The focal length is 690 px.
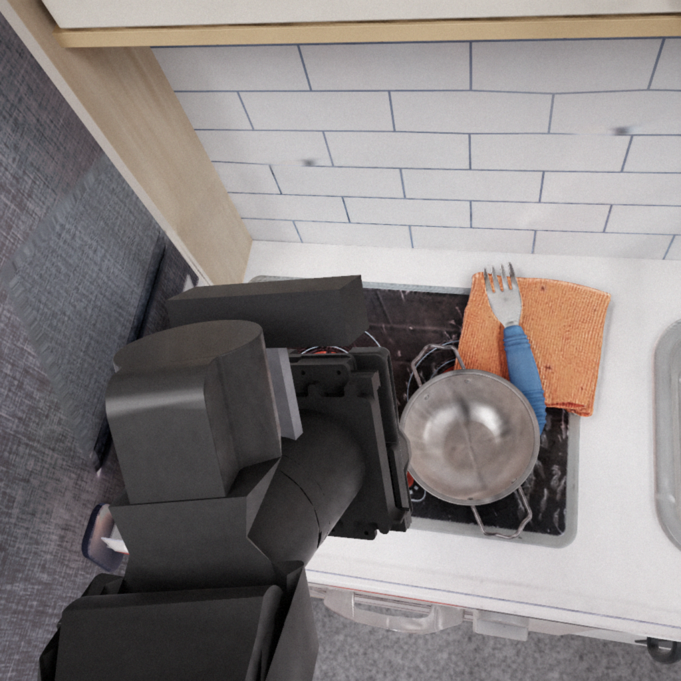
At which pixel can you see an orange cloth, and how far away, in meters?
(568, 317), 0.529 meters

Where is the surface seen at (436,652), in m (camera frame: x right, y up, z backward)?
(0.145, -0.469, -1.044)

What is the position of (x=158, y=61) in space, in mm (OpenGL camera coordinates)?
(-114, 175, -434)

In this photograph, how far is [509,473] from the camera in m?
0.490

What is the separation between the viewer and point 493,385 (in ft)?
1.656

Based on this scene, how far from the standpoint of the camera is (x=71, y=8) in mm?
322

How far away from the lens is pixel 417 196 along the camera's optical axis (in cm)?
52.2

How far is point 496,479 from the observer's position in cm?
49.3

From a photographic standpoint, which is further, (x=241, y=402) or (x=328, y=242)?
(x=328, y=242)

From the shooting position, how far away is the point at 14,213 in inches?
19.68

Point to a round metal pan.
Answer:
(487, 437)

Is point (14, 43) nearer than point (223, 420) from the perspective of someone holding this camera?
No

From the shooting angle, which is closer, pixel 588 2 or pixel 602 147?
pixel 588 2

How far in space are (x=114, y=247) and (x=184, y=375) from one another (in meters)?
0.440

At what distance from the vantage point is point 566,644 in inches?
40.10

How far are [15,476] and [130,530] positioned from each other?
1.084 ft

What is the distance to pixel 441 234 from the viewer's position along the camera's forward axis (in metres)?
0.566

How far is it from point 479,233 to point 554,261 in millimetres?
66

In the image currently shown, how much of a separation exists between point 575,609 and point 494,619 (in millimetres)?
67

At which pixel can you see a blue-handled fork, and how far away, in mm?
[500,301], 544 mm
